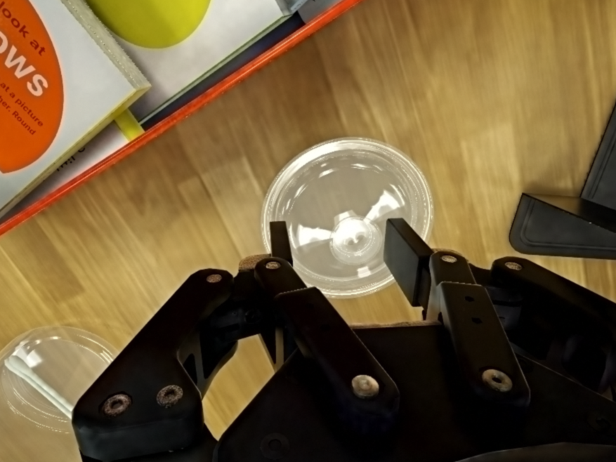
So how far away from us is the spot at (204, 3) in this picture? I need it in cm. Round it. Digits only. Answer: 14
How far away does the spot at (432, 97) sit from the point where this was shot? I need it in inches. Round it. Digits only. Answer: 8
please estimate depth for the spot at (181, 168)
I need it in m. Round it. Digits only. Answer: 0.20
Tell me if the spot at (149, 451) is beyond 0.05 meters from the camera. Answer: Yep.
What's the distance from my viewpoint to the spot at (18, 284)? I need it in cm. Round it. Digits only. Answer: 22
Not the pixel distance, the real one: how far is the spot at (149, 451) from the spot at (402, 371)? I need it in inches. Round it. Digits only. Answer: 2
